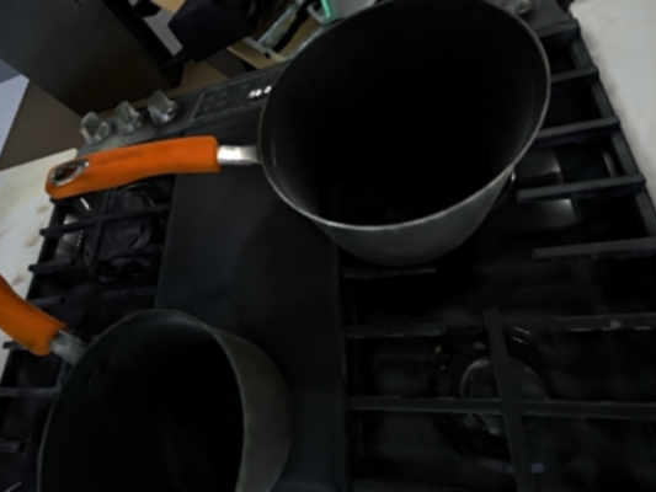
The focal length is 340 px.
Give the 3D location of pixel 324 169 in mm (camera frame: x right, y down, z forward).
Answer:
(-6, -83, 361)

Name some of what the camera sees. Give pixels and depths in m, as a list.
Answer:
- smaller saucepan (196, 390): 0.332 m
- cast iron grate (549, 35): 0.361 m
- range knob (159, 110): 0.536 m
- dark pot (390, 85): 0.325 m

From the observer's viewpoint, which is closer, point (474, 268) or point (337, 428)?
point (337, 428)

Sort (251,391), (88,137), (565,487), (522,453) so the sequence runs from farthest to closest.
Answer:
(88,137) → (565,487) → (522,453) → (251,391)

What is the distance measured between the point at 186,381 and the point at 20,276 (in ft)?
1.381

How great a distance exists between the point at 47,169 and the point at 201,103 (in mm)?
340

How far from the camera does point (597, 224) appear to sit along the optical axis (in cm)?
32.8

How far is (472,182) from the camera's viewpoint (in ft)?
1.067

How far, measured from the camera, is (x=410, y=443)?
12.37 inches

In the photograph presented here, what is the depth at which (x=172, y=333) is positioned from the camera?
28.8cm

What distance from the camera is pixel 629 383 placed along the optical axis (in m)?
0.289

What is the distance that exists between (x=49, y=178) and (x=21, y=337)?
127mm

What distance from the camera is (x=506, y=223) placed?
36.0cm

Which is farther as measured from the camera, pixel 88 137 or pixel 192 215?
pixel 88 137

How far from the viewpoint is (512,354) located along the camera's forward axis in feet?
1.020

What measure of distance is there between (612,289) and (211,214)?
0.415 m

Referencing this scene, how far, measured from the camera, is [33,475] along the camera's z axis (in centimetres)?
41.1

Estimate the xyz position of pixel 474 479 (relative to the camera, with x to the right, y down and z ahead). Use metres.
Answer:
(0.122, 0.197, 0.293)
